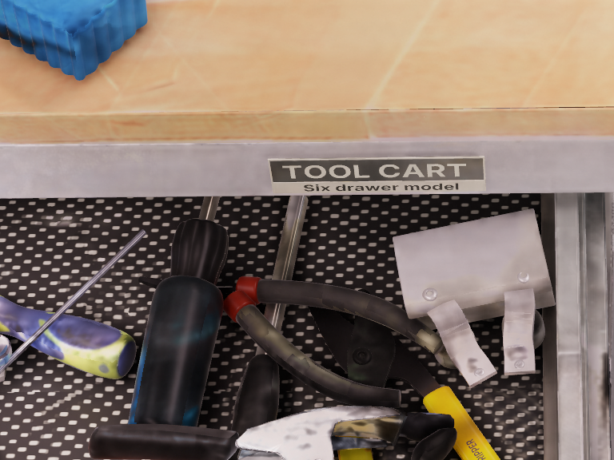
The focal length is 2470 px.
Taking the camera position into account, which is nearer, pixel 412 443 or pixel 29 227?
pixel 412 443

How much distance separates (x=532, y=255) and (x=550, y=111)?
82 mm

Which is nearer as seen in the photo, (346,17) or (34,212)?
(346,17)

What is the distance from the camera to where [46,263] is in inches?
45.26

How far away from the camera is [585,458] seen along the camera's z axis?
3.355 ft

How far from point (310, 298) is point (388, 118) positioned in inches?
4.15

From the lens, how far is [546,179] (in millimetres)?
1063

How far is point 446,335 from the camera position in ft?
3.515

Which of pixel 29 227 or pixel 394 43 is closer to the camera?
pixel 394 43

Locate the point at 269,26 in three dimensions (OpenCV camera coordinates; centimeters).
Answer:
(-1.6, -8.7, 106.4)

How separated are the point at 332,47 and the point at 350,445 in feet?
0.562

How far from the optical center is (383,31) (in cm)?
105.7

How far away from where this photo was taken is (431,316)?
1074mm

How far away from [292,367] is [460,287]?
0.081 meters

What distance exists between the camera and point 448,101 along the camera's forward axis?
1.032 metres

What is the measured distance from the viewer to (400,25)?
1058mm

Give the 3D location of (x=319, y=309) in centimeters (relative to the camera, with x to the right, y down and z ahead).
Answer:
(0.6, 3.6, 110.8)
